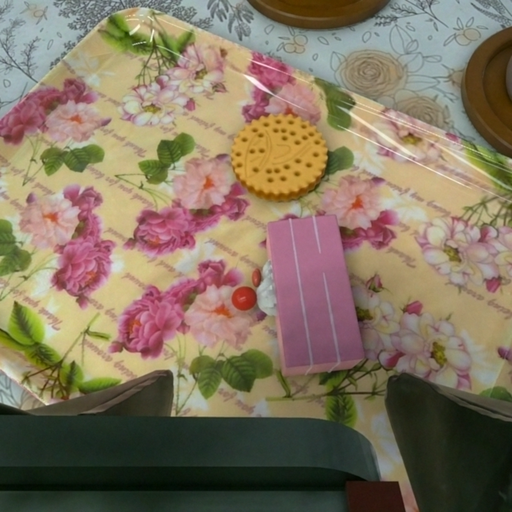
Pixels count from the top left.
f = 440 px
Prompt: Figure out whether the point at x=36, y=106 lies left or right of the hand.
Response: left

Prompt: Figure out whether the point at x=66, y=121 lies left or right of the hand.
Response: left

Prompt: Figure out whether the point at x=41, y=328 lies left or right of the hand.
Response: left

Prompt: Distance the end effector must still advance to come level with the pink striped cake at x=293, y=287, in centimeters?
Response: 5.1

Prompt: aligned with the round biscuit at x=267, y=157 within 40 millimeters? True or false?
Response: True.

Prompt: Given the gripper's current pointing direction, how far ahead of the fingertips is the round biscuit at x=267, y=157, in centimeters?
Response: 12.7

